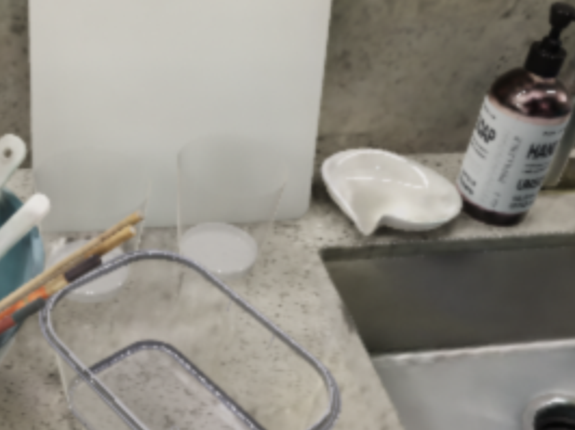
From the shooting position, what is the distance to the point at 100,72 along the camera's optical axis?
2.379 feet

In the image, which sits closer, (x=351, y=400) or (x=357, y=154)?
(x=351, y=400)

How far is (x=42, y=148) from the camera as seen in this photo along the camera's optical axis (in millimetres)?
734

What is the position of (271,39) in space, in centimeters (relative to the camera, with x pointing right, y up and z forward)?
(-1.4, 14.7, 76.3)

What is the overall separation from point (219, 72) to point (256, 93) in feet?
0.128

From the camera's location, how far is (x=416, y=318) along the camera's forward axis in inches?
36.41

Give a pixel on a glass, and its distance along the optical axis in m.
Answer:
(234, 208), 0.700 m

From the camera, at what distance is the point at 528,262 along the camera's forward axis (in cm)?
91.9

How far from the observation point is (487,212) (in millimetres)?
881

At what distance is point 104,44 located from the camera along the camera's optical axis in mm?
717

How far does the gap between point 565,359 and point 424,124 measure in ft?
0.948

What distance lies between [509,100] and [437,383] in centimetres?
29.2

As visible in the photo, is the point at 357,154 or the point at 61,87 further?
the point at 357,154

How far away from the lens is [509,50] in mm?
923

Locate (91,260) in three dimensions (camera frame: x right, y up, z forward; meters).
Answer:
(-0.109, -0.025, 0.501)

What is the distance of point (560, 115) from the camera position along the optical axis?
2.697 ft

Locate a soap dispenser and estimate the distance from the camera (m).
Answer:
(500, 148), 0.842 m

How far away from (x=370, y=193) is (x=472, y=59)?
0.550 feet
